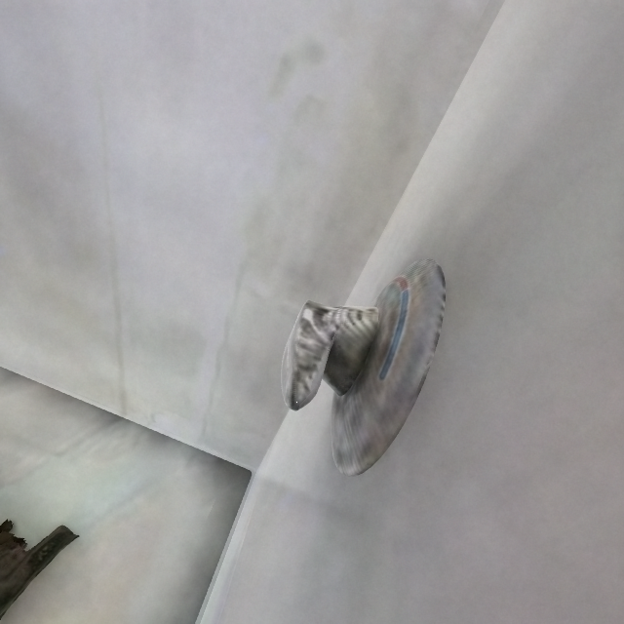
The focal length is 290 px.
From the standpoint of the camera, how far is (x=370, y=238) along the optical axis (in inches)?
21.51

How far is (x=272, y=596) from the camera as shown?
0.25 meters

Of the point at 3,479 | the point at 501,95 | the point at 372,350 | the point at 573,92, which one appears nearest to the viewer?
the point at 573,92

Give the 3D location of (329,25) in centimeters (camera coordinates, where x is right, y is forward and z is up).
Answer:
(2.3, 40.1, 39.2)

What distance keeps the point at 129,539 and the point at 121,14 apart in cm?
121.1

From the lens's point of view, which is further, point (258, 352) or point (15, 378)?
point (15, 378)

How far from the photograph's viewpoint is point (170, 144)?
0.53 metres

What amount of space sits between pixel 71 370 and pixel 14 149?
0.71m

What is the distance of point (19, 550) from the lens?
71.7cm

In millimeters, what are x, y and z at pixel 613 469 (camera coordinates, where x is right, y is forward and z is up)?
(62, 61, -33)

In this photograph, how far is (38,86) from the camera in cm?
52.6

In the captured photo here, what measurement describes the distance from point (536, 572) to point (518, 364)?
5.5cm

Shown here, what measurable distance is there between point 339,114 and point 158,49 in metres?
0.30

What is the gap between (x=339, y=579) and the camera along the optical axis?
0.15 metres

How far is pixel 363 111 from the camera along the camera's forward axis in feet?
1.46

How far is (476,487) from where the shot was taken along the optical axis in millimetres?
92

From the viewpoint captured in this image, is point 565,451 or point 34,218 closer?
point 565,451

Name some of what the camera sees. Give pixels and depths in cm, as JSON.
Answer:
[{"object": "brown towel", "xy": [30, 562], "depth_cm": 71.4}]
